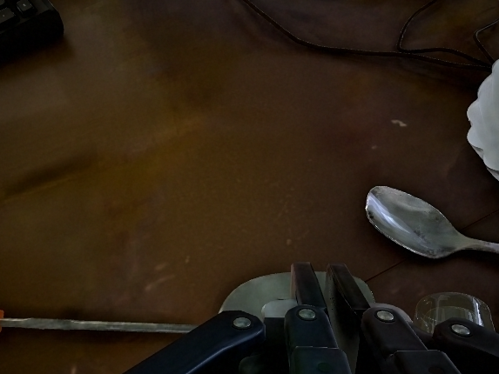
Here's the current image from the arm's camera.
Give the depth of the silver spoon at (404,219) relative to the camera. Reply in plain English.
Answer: The camera is separated from the silver spoon by 287 mm.
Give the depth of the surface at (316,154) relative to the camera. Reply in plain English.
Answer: The camera is separated from the surface at (316,154) by 318 mm.
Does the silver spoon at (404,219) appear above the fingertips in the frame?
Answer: Yes.
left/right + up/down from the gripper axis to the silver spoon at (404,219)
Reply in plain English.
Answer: To line the gripper up with the silver spoon at (404,219) in its own frame, it should move 76 mm to the right and 11 mm down.
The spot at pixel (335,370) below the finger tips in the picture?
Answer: Yes.
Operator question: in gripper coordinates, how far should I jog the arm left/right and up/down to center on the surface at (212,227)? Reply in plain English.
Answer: To line the gripper up with the surface at (212,227) in its own frame, it should move 46 mm to the left and 16 mm down.
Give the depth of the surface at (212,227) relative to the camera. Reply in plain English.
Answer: The camera is separated from the surface at (212,227) by 288 mm.
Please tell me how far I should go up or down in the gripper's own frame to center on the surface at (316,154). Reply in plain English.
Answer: The TCP, moving up or down in the gripper frame to center on the surface at (316,154), needs to go 24 mm up.
